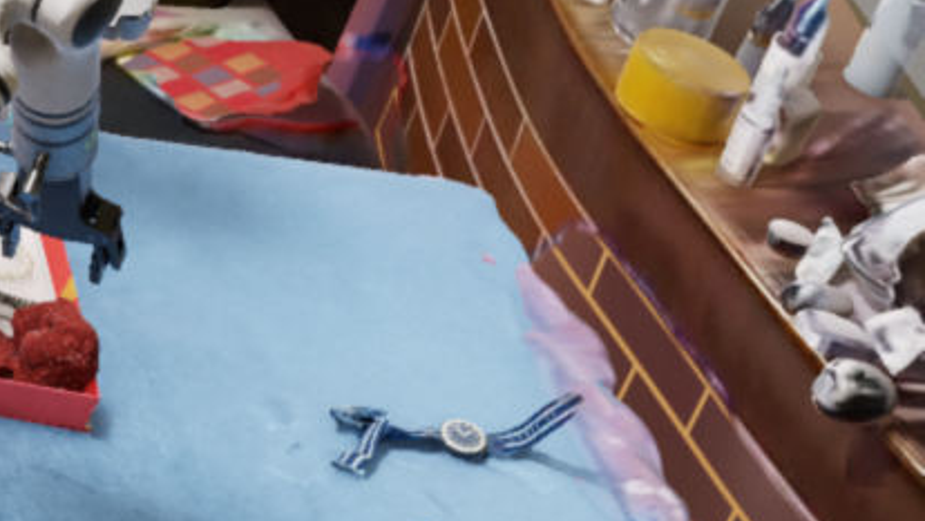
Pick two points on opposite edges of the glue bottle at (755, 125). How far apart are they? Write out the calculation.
Physical span ≈ 11.3 cm
Endpoints: (728, 181), (786, 65)
Span in pixels = √((786 − 728)² + (181 − 65)²) = 130 px
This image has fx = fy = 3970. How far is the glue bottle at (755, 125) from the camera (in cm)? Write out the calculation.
Depth = focal length × physical span / span in pixels = 3970 × 11.3 / 130 = 345.1 cm
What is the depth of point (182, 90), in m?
3.857
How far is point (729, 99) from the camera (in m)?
3.387
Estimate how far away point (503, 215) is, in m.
3.655
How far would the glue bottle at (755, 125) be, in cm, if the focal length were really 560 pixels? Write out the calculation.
Depth = focal length × physical span / span in pixels = 560 × 11.3 / 130 = 48.7 cm
